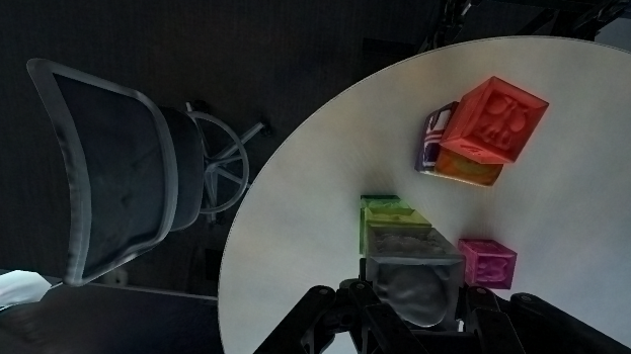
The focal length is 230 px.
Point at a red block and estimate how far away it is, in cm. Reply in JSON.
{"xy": [482, 133], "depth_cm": 19.8}
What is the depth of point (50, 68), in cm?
39.1
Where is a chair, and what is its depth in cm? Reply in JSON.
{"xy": [140, 199], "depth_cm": 57.8}
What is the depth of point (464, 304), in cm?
12.4
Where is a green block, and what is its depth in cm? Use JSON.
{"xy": [380, 204], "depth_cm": 26.7}
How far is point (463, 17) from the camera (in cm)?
37.5
